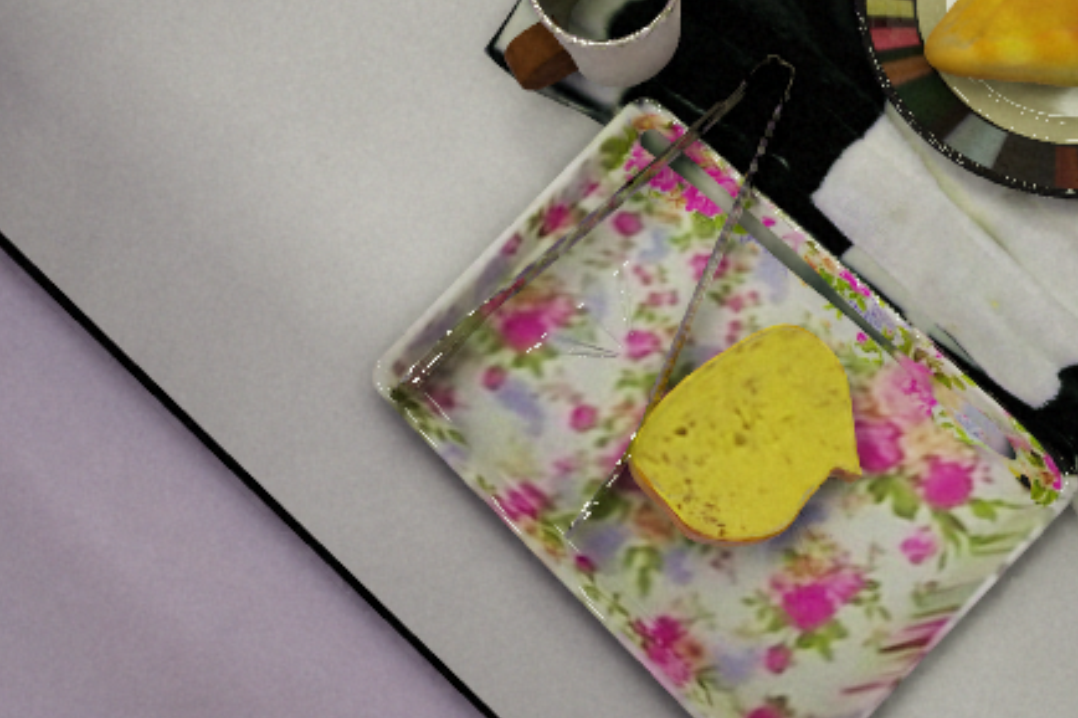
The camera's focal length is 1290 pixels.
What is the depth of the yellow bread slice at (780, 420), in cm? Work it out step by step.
Actual size ≈ 11.4 cm
Edges: (659, 506), (846, 375)
Apparent size = sqrt((846 - 659)^2 + (506 - 375)^2) = 228 px
Depth = focal length * actual size / apparent size = 1290 * 11.4 / 228 = 64.5 cm
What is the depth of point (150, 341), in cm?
73.3
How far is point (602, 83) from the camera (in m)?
0.705
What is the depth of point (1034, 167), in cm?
65.3
